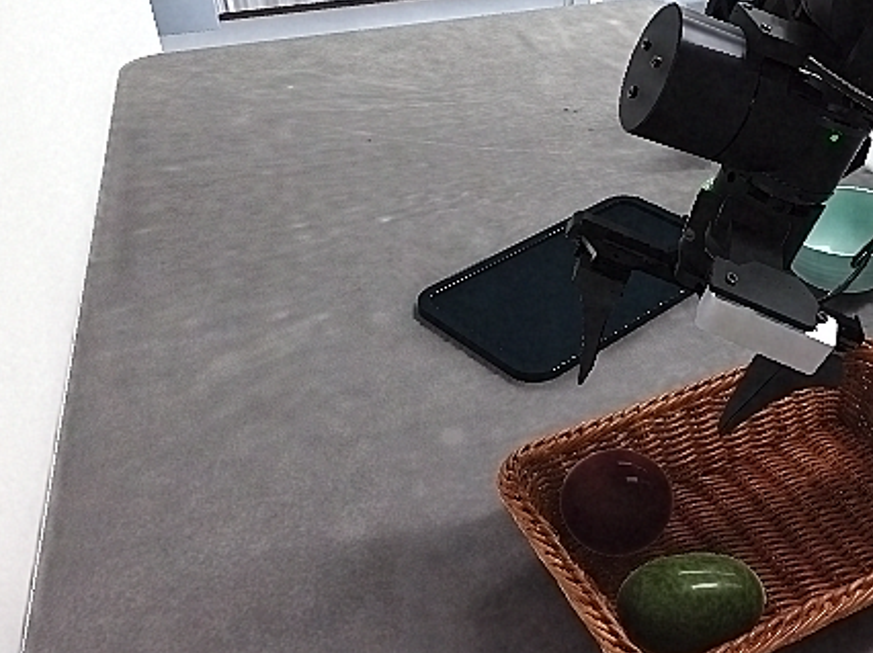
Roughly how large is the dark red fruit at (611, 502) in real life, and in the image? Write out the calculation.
Real span ≈ 6.9 cm
Edge pixels: (559, 502), (673, 502)
Span in the image = 673 − 559 = 114 px
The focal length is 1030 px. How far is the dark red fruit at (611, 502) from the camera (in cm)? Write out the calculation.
Distance = focal length × real span ÷ span in the image = 1030 × 6.9 ÷ 114 = 62.3 cm
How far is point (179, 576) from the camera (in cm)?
65.3
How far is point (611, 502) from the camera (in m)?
0.60
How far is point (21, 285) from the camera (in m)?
0.76
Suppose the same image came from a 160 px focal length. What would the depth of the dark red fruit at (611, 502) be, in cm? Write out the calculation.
Distance = focal length × real span ÷ span in the image = 160 × 6.9 ÷ 114 = 9.7 cm
